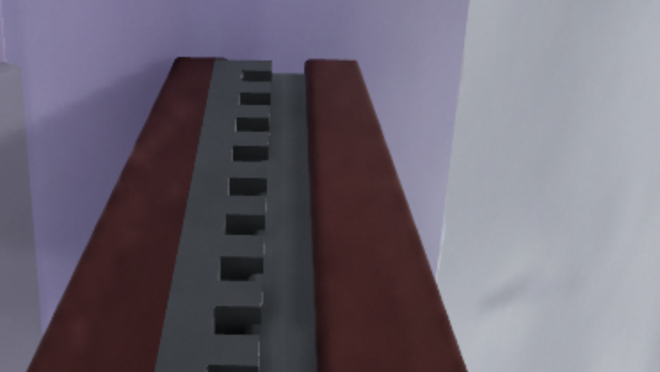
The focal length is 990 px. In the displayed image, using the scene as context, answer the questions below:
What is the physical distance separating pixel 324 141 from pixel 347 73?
0.011m

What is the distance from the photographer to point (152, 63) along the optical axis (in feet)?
0.227

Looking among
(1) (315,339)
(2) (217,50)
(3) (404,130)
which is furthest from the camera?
(3) (404,130)

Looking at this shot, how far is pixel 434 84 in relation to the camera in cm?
10.5

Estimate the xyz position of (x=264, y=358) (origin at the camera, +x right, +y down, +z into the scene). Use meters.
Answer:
(-0.003, 0.007, 0.040)

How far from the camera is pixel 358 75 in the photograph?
2.66 inches

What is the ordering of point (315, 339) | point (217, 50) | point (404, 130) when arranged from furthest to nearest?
point (404, 130) > point (217, 50) > point (315, 339)

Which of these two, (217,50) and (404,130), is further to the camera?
(404,130)

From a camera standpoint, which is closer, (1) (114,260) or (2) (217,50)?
(1) (114,260)

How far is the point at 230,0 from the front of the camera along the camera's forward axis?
0.243ft

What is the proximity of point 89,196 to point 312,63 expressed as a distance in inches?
0.72

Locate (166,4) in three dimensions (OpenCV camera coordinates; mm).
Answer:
(-11, -13, 68)

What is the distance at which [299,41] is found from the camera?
83 millimetres

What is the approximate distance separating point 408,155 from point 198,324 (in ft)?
0.217

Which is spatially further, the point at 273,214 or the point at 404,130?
the point at 404,130

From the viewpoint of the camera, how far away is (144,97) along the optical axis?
70 mm

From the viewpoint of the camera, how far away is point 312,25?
0.083 meters

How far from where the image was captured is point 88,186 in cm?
6.8

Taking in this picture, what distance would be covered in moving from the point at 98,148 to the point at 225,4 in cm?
1.5

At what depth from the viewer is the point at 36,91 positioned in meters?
0.061

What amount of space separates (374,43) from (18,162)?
0.132 feet

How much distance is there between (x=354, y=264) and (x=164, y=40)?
0.030m

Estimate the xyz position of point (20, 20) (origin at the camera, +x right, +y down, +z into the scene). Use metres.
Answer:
(-0.019, -0.010, 0.059)
